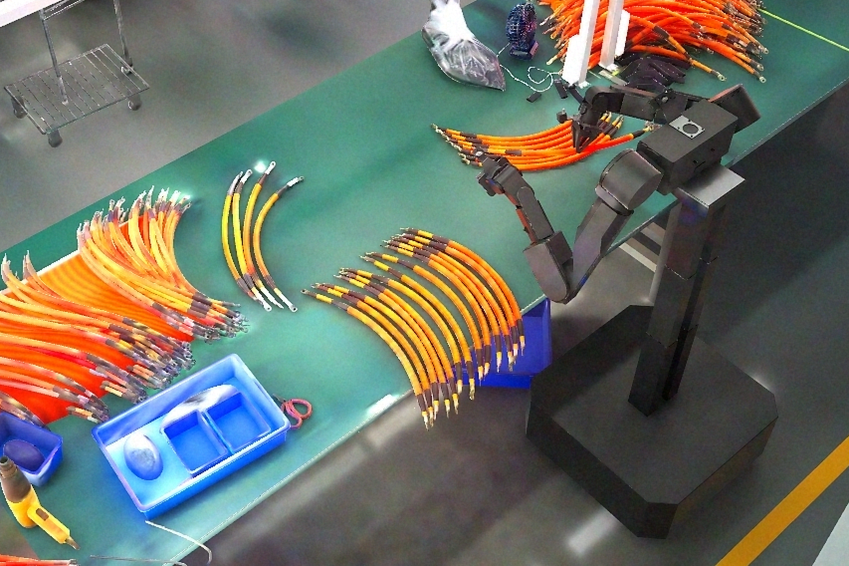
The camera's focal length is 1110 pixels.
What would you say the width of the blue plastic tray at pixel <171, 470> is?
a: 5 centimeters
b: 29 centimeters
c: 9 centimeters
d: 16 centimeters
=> b
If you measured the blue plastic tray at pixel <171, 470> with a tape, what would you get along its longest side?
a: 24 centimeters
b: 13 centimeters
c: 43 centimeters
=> c
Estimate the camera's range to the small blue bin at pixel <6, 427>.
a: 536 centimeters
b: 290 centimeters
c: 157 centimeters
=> b
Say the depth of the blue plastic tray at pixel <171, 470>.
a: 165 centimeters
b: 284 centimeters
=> b
